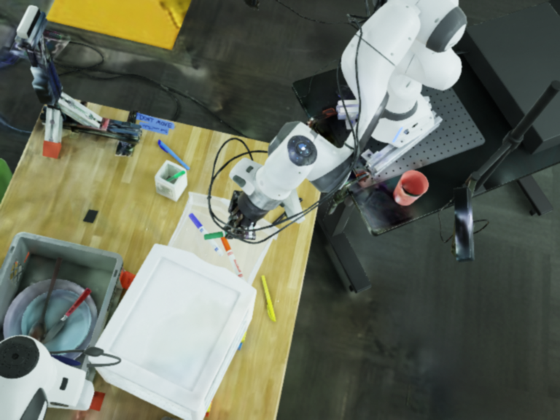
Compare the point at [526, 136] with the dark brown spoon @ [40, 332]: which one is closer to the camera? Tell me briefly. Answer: The dark brown spoon @ [40, 332], I think.
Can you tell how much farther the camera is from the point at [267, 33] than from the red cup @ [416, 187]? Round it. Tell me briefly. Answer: Estimated 4 feet.
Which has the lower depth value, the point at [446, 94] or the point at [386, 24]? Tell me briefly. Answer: The point at [386, 24], I think.
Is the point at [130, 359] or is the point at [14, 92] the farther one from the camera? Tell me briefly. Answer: The farther one is the point at [14, 92].
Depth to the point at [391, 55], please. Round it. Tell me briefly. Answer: Approximately 4 feet.
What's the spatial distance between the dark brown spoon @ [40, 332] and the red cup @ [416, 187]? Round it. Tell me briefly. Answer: Roughly 4 feet.
